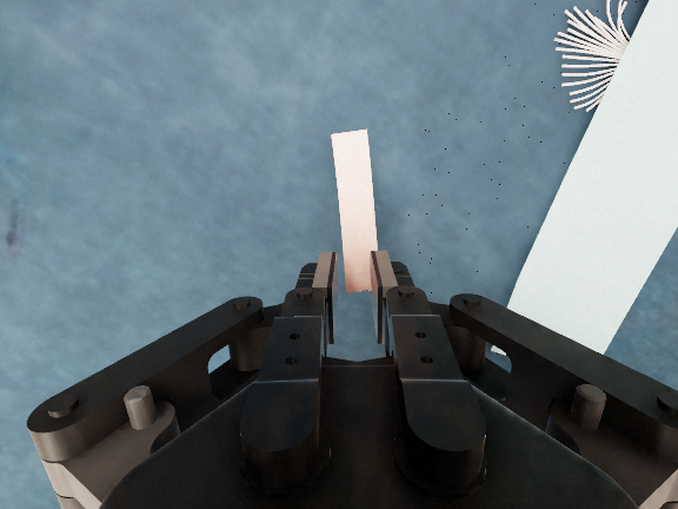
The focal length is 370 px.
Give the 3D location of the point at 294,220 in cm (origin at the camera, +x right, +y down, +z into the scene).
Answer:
(-2.6, -1.9, 21.7)

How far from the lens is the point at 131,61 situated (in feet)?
0.660

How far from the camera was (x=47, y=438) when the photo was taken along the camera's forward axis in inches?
2.67

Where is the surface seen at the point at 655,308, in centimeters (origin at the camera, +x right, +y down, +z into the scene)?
(18.1, 3.1, 21.5)

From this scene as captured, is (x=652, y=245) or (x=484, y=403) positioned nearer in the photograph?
(x=484, y=403)

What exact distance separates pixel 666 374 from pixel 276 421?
0.268 m

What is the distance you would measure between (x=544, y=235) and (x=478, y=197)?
42 millimetres

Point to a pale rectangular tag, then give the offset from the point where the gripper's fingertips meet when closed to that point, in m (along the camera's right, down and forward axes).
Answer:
(626, 154), offset (0.143, -0.062, 0.040)

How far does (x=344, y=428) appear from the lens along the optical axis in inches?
2.68

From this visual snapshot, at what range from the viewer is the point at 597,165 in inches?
7.73

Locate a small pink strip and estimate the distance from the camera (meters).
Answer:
(360, 194), 0.161 meters

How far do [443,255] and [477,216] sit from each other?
0.093ft

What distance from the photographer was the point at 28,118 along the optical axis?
0.213 m

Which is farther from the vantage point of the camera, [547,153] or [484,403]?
[547,153]

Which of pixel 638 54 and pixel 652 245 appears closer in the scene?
pixel 638 54

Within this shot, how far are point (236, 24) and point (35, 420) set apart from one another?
19.4cm

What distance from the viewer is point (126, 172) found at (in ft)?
0.711

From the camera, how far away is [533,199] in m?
0.205

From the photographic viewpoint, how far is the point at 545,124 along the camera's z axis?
195mm
